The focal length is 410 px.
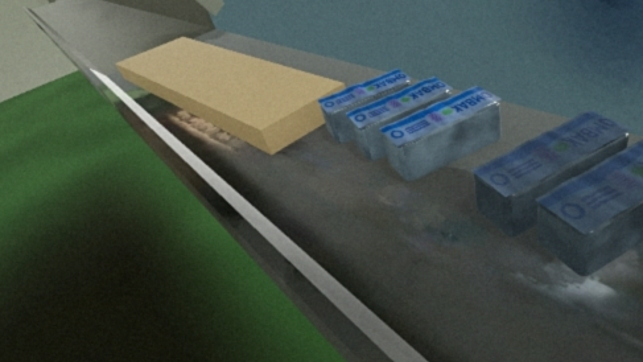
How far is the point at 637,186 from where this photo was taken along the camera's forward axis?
136 mm

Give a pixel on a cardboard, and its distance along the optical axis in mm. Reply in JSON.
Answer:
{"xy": [283, 110], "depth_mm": 277}

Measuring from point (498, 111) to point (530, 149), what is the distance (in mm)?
45

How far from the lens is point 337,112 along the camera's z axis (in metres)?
0.246

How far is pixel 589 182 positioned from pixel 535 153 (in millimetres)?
26

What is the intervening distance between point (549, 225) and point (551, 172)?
23 millimetres

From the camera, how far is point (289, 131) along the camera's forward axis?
10.84 inches

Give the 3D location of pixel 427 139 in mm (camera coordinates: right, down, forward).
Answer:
(53, -21, 200)

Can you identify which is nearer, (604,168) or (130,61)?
(604,168)

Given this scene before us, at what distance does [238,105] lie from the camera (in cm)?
30.5

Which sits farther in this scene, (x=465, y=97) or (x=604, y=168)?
(x=465, y=97)

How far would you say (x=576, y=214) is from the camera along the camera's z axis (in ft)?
0.445

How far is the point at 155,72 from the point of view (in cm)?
42.8

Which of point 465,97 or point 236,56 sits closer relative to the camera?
point 465,97

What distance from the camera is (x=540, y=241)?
155 millimetres

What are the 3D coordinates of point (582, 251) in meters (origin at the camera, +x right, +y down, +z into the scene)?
(0.091, 0.024, 0.135)

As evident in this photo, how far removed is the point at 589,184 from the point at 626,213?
0.017m

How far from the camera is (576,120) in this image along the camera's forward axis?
6.82 inches
